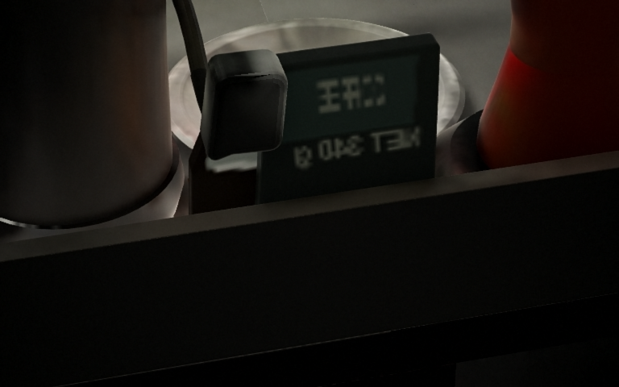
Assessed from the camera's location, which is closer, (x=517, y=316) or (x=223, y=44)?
(x=517, y=316)

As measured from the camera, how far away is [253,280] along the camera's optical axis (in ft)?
2.765

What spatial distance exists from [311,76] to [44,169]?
213mm

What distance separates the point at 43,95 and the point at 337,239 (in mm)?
206

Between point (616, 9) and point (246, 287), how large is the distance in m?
0.284

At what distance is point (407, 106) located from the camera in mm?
820

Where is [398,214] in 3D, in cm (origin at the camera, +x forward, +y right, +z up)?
(83.7, 5.3, -1.3)

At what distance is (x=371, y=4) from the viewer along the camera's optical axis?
1242mm

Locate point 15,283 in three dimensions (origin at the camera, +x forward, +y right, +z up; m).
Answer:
(0.807, -0.168, -0.051)

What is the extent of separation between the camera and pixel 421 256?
0.860 m

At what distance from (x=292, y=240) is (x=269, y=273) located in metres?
0.027

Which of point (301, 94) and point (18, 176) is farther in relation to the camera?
point (18, 176)

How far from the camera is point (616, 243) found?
88.7 cm

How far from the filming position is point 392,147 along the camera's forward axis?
0.834m

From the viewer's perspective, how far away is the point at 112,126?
2.971 feet

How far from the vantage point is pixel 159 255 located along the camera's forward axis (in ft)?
2.682

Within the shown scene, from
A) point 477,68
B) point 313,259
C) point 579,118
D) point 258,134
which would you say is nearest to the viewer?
point 258,134

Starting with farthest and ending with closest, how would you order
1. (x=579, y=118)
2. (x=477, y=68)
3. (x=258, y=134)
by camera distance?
(x=477, y=68) > (x=579, y=118) > (x=258, y=134)

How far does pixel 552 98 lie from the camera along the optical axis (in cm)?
90.1

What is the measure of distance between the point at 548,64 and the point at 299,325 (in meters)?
0.228

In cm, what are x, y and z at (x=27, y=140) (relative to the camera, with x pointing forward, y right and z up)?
(89.9, -17.9, 3.4)

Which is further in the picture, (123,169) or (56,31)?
(123,169)

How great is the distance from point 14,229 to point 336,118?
254 millimetres
